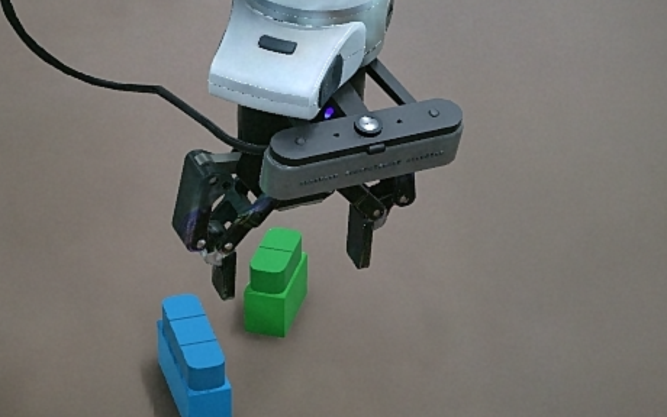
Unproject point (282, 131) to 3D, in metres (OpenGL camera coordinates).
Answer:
(-0.029, 0.043, -1.391)

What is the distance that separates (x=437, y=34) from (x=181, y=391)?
60.9 centimetres

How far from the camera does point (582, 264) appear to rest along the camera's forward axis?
193.8 centimetres

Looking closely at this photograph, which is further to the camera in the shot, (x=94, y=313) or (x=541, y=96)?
(x=541, y=96)

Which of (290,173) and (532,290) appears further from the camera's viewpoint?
(532,290)

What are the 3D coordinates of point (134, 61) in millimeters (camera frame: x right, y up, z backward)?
(-177, 131, -2203)

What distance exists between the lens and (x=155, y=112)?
2.129 meters

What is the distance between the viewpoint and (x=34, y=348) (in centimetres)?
183.8

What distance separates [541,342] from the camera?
6.070 feet

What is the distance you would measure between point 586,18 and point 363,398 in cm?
61.4

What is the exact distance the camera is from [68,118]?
212.0 centimetres

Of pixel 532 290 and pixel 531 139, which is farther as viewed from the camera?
pixel 531 139

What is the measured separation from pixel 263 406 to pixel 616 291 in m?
0.305

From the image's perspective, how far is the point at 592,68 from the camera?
7.208 feet

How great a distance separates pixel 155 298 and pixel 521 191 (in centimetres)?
32.8

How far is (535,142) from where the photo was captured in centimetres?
209.1

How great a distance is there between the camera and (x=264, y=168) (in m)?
1.389

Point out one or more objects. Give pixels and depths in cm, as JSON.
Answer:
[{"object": "blue block", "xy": [202, 367], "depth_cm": 172.4}, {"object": "green block", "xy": [271, 265], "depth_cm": 183.0}]
